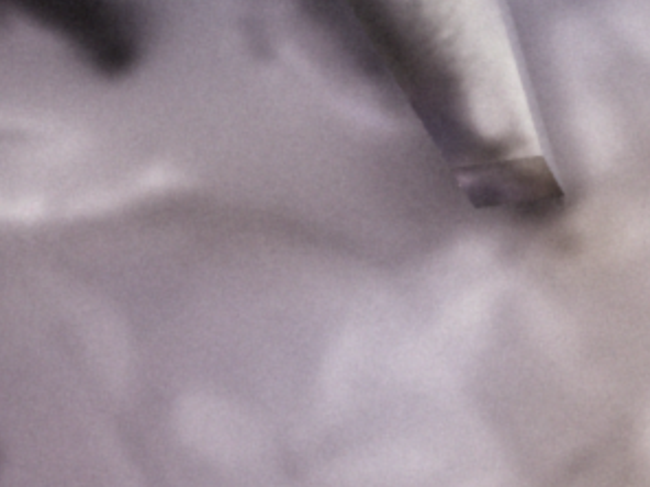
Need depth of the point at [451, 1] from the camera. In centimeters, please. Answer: 41.2 cm
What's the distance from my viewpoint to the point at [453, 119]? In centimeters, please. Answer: 40.2 cm
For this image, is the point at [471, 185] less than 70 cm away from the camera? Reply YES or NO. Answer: YES
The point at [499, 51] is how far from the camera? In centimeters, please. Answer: 40.5 cm
